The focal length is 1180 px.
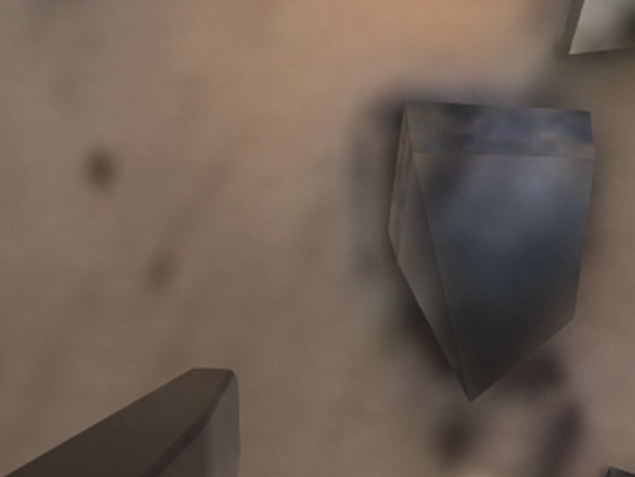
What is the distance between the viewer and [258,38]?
164 millimetres

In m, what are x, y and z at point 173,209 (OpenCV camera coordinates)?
(-0.020, -0.004, 0.172)

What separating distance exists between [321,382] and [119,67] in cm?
5.4

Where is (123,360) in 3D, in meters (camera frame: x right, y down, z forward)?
(-0.028, 0.018, 0.179)

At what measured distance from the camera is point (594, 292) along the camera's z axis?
16.9 centimetres

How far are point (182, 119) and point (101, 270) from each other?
0.084 feet

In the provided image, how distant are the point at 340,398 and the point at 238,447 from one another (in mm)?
67

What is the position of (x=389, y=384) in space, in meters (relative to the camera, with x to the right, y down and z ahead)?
(0.011, 0.022, 0.176)

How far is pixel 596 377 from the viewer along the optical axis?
173 mm

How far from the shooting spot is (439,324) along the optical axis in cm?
16.4

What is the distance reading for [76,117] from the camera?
169 millimetres

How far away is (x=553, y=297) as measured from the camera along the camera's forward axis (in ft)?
0.525

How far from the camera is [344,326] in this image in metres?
0.174

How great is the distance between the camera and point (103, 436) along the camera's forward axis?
3.58 inches

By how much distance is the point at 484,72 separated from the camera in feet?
0.531
